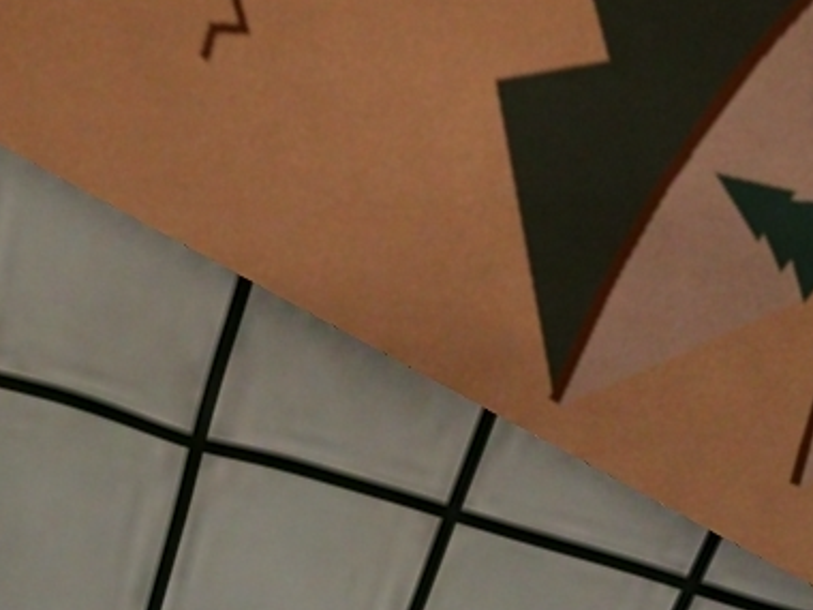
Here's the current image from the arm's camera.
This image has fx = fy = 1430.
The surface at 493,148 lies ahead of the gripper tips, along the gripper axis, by 7.2 centimeters.
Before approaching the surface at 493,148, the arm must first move 0.5 centimeters to the right and 1.1 centimeters up.
